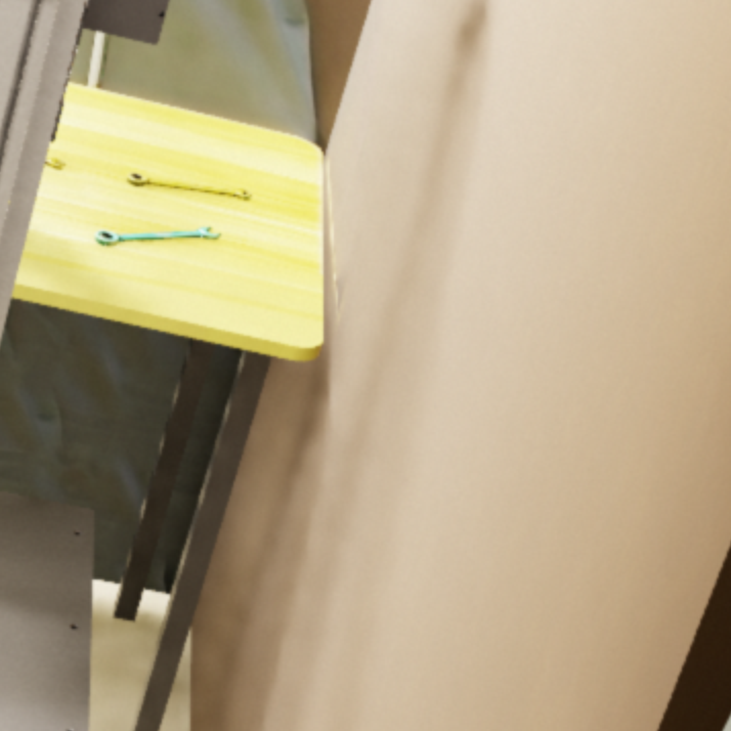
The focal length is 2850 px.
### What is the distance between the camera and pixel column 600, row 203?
2.23 meters.

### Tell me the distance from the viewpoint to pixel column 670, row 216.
2.02 meters.

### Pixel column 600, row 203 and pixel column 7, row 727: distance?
1.08 meters.

